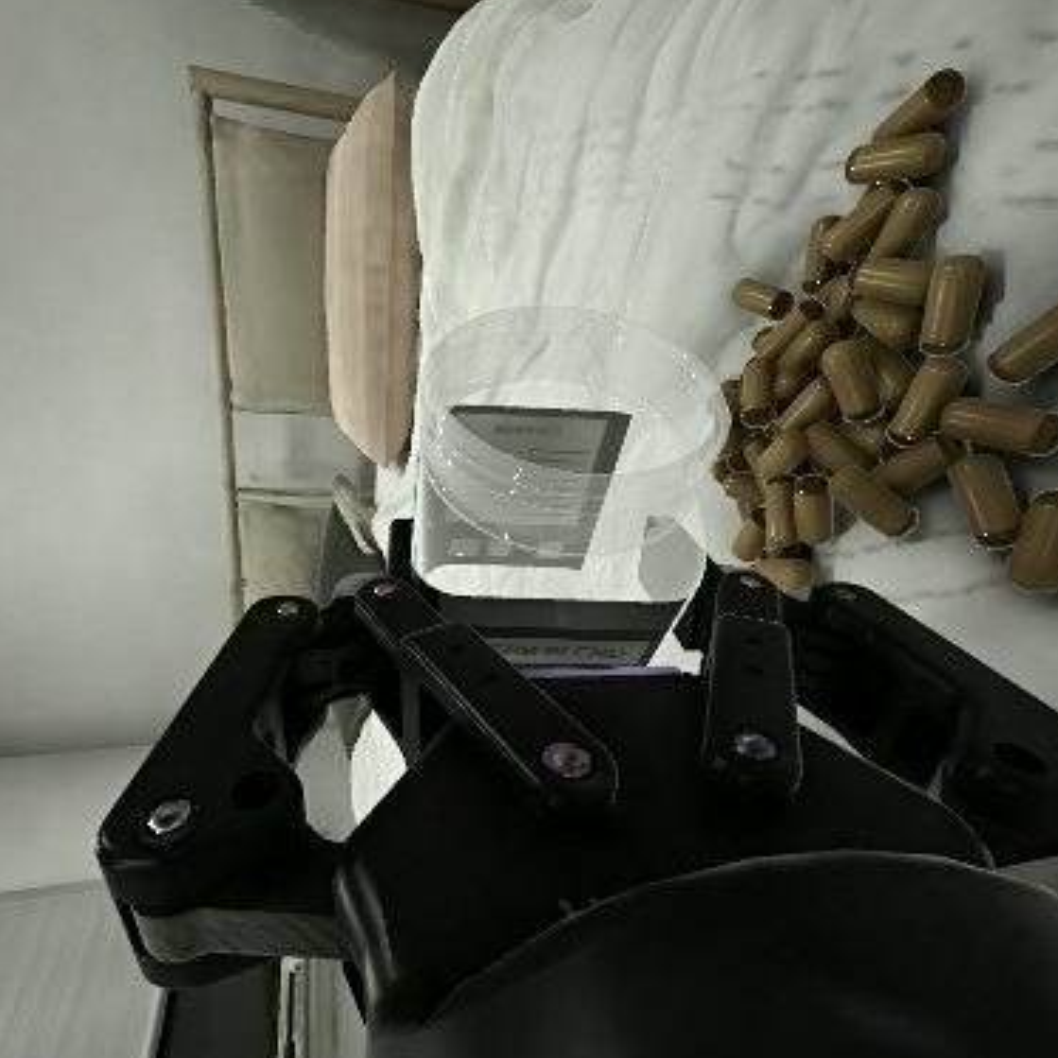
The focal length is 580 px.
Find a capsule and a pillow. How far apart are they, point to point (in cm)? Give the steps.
Capsule: pixel (968, 477), depth ≈ 15.9 cm
Pillow: pixel (367, 214), depth ≈ 106.4 cm
Offset in the image plane ≈ 65.5 cm
Depth offset = 106.4 − 15.9 = 90.5 cm
Distance = √(offset in the image plane² + depth offset²) = √(65.5² + 90.5²) = 111.7 cm
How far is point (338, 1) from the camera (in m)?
1.361
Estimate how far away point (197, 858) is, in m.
0.068
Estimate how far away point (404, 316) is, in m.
1.138
